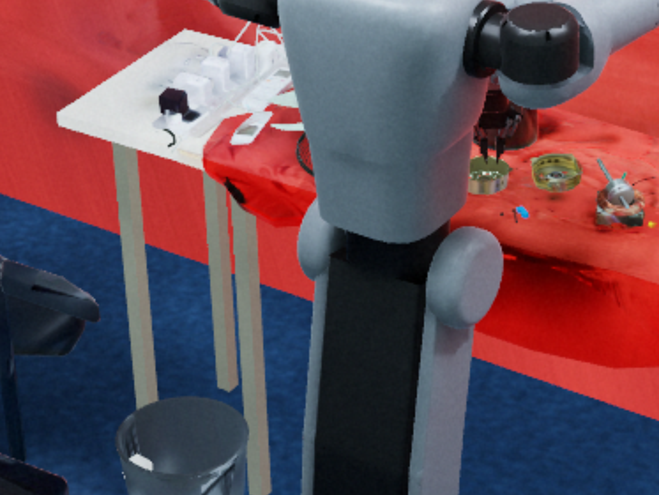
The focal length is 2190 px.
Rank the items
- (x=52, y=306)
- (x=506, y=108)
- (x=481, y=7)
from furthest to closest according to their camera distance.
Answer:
(x=52, y=306) > (x=506, y=108) > (x=481, y=7)

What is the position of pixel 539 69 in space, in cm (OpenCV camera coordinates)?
(26.5, -22.4, 276.8)

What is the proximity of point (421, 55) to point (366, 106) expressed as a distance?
0.11 m

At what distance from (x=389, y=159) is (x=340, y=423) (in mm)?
469

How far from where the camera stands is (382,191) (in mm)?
2927

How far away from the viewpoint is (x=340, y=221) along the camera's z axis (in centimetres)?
300.2

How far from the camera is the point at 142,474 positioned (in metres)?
3.75

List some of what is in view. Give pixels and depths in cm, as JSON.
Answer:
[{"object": "waste basket", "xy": [161, 455], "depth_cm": 394.6}, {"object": "gold motor housing", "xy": [573, 177], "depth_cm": 349.1}, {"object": "copper wound stator", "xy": [628, 216], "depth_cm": 337.6}]

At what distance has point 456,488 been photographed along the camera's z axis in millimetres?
3239

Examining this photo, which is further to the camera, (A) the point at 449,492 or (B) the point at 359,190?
(A) the point at 449,492

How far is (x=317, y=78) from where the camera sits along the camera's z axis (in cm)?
287.8

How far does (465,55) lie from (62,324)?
131.2cm

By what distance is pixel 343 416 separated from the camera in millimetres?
3164

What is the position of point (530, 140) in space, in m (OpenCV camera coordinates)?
(0.332, -0.176, 3.627)

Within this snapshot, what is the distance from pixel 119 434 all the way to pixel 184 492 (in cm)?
17.2

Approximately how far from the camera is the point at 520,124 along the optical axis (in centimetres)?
359.9

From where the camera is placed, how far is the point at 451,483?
3.22 m

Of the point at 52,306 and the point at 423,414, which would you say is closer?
the point at 423,414
